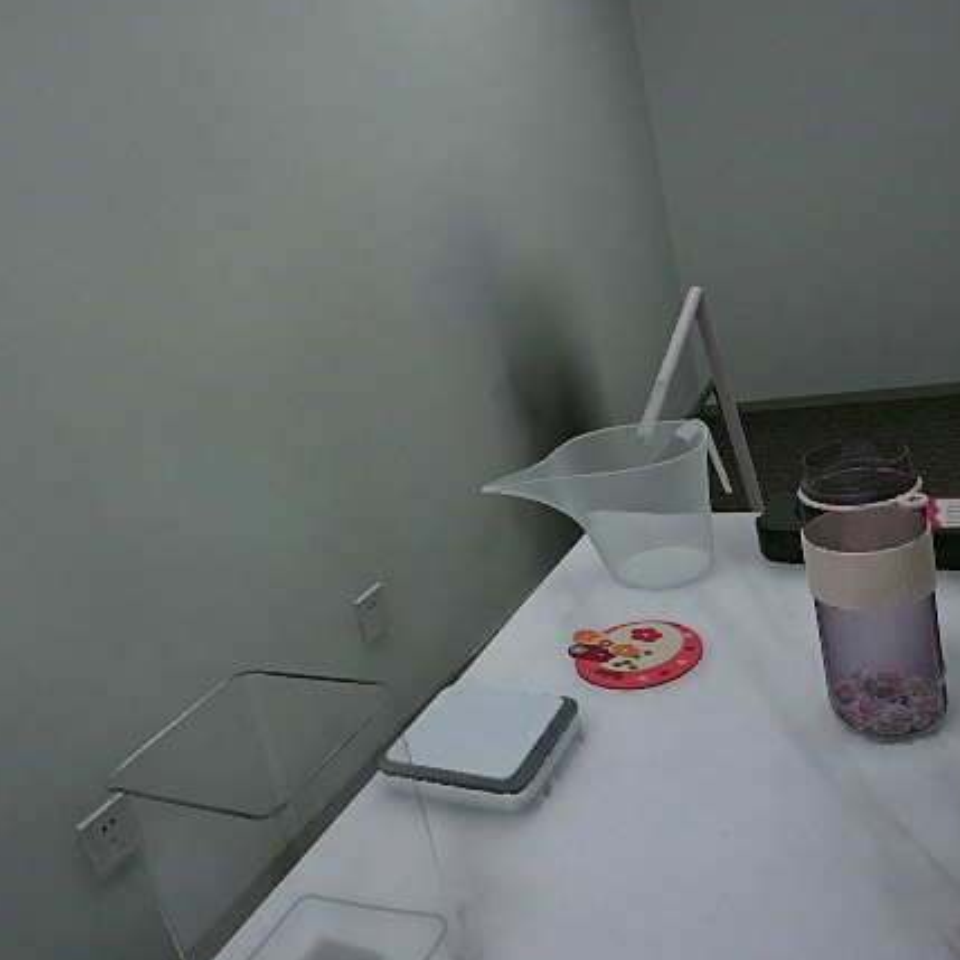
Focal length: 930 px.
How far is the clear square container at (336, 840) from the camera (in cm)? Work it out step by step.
Actual span ≈ 16.1 cm
Edges: (145, 876), (422, 802)
Span in pixels = √((422 − 145)² + (876 − 802)²) = 287 px
Depth = focal length × actual span / span in pixels = 930 × 16.1 / 287 = 52.2 cm
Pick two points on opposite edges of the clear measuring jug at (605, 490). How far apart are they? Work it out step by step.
Actual span ≈ 17.7 cm
Edges: (587, 434), (639, 588)
Span in pixels = √((639 − 587)² + (588 − 434)²) = 163 px
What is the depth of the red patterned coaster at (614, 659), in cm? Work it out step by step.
Actual span ≈ 11.3 cm
Edges: (575, 664), (702, 646)
Span in pixels = √((702 − 575)² + (664 − 646)²) = 128 px
Depth = focal length × actual span / span in pixels = 930 × 11.3 / 128 = 82.1 cm
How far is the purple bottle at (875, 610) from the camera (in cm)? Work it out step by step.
Actual span ≈ 20.8 cm
Edges: (855, 438), (890, 738)
Span in pixels = √((890 − 855)² + (738 − 438)²) = 302 px
Depth = focal length × actual span / span in pixels = 930 × 20.8 / 302 = 64.1 cm
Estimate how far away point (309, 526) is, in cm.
192.9
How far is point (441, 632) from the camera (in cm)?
231.8
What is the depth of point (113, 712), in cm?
149.8
